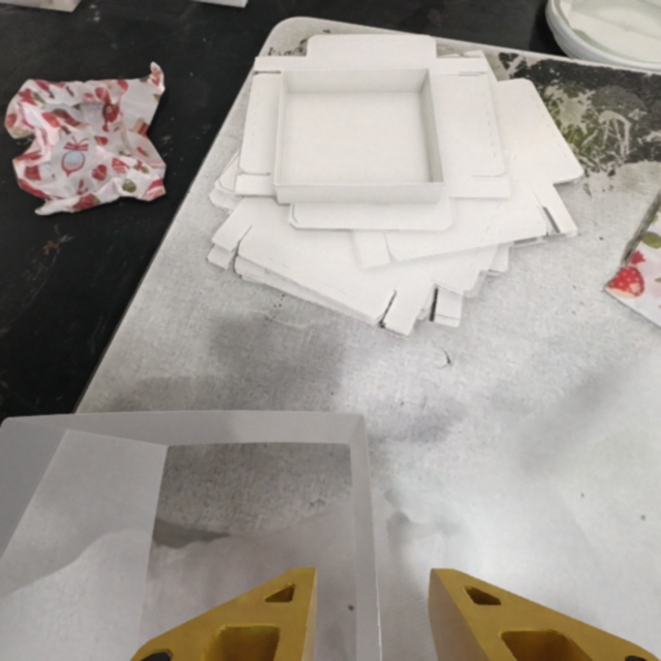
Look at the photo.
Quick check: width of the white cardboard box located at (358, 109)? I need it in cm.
Approximately 11 cm.
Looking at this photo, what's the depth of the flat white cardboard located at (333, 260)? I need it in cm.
Depth: 22 cm.
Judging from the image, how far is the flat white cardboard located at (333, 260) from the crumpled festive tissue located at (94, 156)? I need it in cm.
I'd say 21 cm.
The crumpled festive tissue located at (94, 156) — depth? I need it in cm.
About 28 cm.
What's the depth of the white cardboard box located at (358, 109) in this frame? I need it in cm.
Maybe 26 cm.
